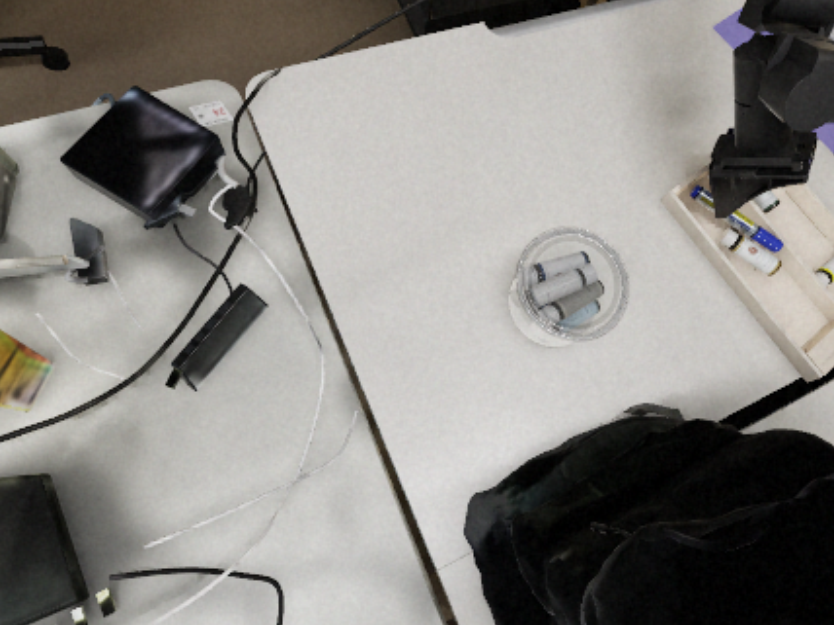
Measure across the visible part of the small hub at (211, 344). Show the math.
Actual size: about 10.4 cm
Edges: (181, 379), (255, 294)
Size in the image = sqrt((255 - 181)^2 + (379 - 294)^2) = 113 px
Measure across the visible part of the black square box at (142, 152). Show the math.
Actual size: about 12.2 cm
Edges: (97, 120), (197, 192)
Size in the image = sqrt((197 - 97)^2 + (192 - 120)^2) = 123 px
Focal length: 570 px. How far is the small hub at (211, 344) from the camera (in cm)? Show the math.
Distance from the camera = focal length * actual size / size in the image = 570 * 10.4 / 113 = 52.5 cm
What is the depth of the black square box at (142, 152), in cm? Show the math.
Distance from the camera = focal length * actual size / size in the image = 570 * 12.2 / 123 = 56.5 cm
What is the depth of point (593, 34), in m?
0.812
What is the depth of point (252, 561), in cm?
53.1
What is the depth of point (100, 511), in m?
0.521
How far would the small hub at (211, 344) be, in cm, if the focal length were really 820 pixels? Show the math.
Distance from the camera = focal length * actual size / size in the image = 820 * 10.4 / 113 = 75.5 cm
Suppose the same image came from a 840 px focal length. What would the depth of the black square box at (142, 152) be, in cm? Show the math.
Distance from the camera = focal length * actual size / size in the image = 840 * 12.2 / 123 = 83.3 cm
